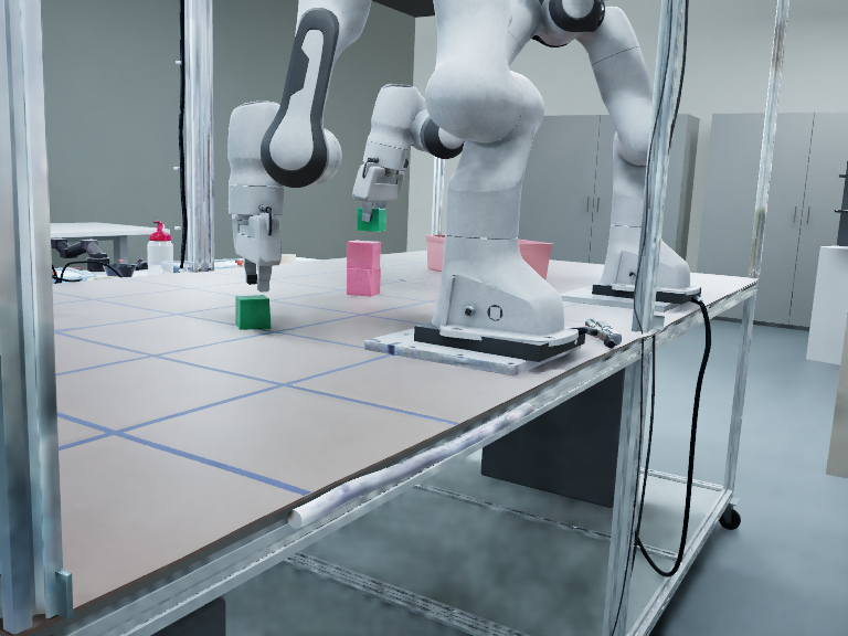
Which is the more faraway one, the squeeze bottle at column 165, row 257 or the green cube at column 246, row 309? the squeeze bottle
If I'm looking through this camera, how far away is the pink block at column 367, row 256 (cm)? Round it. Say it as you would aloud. one hundred seventy centimetres
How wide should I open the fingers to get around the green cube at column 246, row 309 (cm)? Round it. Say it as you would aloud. six centimetres
